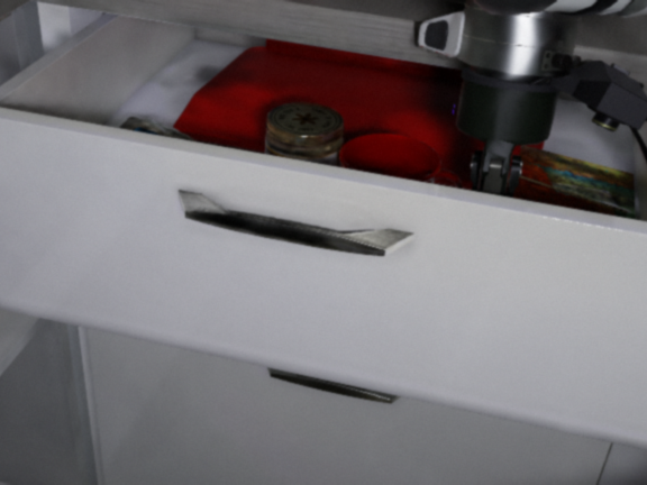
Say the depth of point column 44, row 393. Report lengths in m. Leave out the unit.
1.167
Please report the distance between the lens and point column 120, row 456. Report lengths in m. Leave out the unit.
1.247
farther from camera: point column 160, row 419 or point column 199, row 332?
point column 160, row 419
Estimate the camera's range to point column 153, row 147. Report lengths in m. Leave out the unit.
0.634
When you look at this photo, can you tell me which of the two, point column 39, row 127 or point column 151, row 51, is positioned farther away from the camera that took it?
point column 151, row 51
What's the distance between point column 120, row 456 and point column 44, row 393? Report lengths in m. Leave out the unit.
0.157
